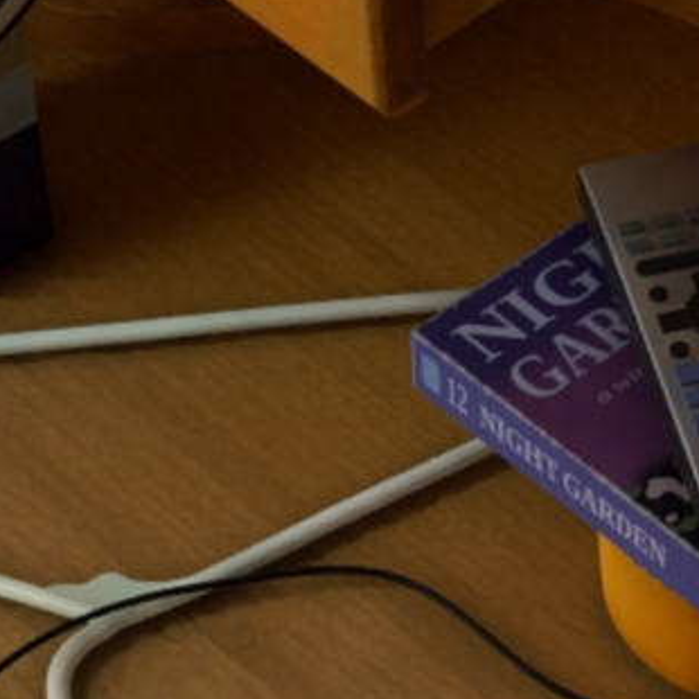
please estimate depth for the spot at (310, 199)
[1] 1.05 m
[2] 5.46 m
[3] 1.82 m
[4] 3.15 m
3
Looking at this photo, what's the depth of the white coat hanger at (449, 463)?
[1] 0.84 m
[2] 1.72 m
2
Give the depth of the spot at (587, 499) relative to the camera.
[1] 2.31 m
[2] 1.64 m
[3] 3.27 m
2
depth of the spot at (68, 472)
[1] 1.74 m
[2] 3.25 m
1
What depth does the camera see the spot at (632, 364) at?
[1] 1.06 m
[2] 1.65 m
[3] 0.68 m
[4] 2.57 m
2
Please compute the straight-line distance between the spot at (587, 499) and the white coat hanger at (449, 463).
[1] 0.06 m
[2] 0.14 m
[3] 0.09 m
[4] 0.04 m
3
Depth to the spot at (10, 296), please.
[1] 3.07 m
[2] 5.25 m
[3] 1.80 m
3
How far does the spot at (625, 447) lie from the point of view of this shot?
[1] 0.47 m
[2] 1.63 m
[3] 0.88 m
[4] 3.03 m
2
